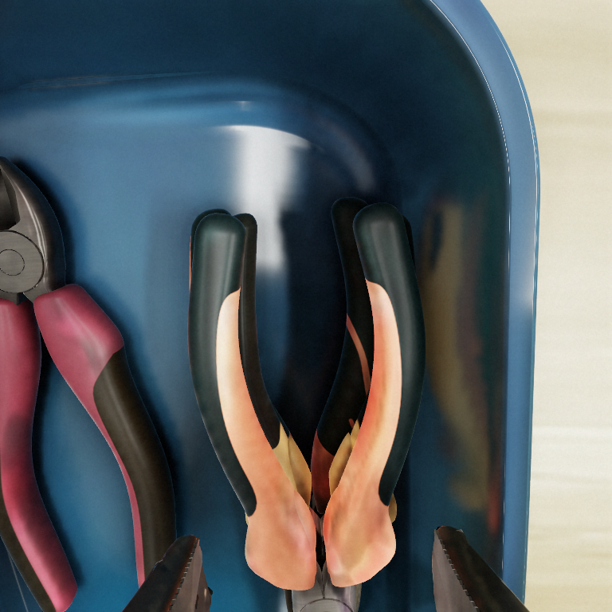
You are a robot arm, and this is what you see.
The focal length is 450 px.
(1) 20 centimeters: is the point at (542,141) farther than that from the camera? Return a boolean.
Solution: False
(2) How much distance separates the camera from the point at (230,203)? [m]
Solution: Approximately 0.129 meters
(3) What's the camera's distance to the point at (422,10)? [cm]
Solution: Approximately 6.8 centimeters
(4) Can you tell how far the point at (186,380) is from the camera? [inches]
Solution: Approximately 5.6 inches
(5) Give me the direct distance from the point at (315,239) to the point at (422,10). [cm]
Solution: Approximately 7.1 centimeters
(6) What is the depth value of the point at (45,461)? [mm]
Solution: Approximately 150 millimeters
